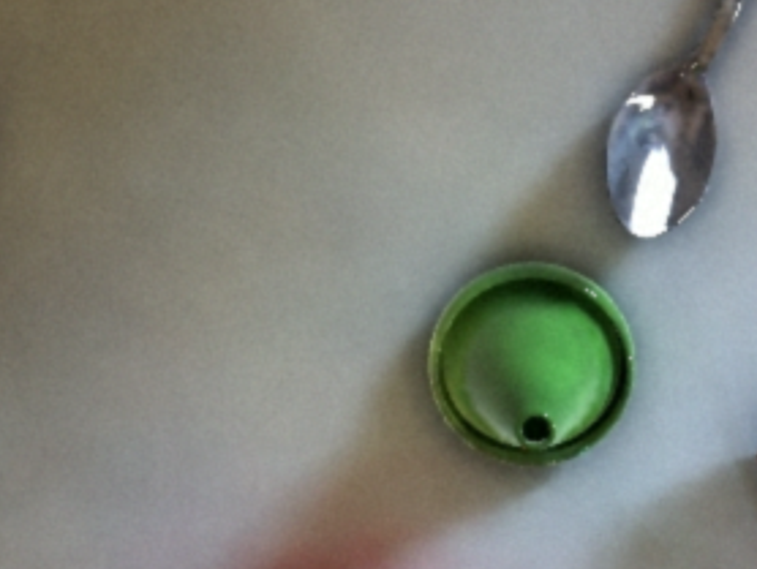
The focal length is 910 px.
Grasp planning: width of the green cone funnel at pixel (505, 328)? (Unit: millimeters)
Somewhere near 67 mm.
